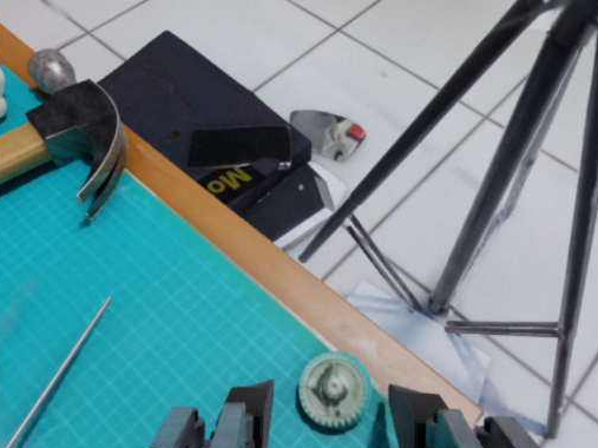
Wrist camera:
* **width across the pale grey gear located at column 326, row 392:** 29 millimetres.
